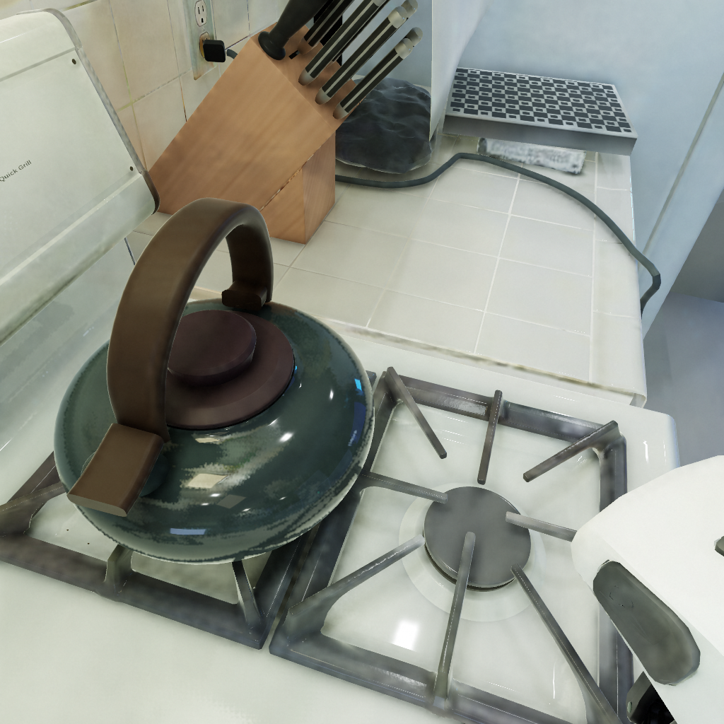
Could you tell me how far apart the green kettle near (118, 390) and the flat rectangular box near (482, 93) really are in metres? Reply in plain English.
Straight-line distance, the green kettle near (118, 390) to the flat rectangular box near (482, 93): 0.819 meters.

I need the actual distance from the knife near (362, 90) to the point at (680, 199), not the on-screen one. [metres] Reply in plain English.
A straight line from the knife near (362, 90) to the point at (680, 199) would be 0.830 meters long.

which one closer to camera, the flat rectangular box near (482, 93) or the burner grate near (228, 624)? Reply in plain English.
Out of the flat rectangular box near (482, 93) and the burner grate near (228, 624), closest to the camera is the burner grate.

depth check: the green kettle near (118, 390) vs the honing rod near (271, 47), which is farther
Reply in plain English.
Of the green kettle near (118, 390) and the honing rod near (271, 47), the one farther from the camera is the honing rod.

